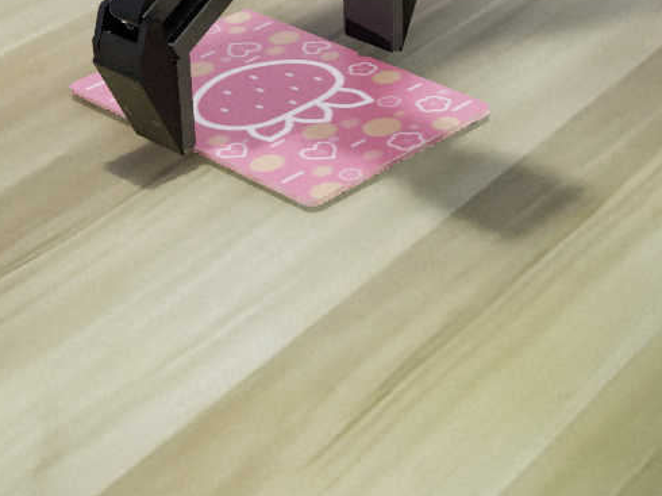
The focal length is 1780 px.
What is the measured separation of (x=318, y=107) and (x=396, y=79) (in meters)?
0.038

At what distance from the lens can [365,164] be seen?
640mm

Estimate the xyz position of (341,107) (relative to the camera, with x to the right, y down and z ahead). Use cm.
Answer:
(0.4, -5.4, 67.9)

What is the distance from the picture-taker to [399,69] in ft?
2.315

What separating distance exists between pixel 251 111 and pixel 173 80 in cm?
5.7

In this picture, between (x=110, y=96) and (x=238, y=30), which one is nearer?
(x=110, y=96)

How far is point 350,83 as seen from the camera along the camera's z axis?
696 mm

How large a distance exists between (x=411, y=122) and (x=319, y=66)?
0.060 metres

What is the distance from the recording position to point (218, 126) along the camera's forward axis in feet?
2.190

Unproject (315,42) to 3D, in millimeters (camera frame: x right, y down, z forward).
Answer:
(-6, -84, 728)

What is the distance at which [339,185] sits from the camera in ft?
2.059

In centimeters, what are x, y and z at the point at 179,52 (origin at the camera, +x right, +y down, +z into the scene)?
(-5.3, -6.9, 62.3)

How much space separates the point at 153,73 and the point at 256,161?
0.171ft

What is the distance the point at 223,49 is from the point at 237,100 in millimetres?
47

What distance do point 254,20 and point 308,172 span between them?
133mm

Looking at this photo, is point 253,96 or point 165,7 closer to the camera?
point 165,7

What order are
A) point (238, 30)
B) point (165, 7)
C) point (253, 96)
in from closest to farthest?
point (165, 7) < point (253, 96) < point (238, 30)

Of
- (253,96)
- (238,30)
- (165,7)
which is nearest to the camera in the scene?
(165,7)

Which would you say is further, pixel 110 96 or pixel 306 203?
pixel 110 96

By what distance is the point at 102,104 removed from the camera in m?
0.689

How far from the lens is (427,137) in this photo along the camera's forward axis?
65.7 cm

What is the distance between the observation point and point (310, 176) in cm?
63.4

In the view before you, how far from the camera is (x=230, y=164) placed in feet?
2.110
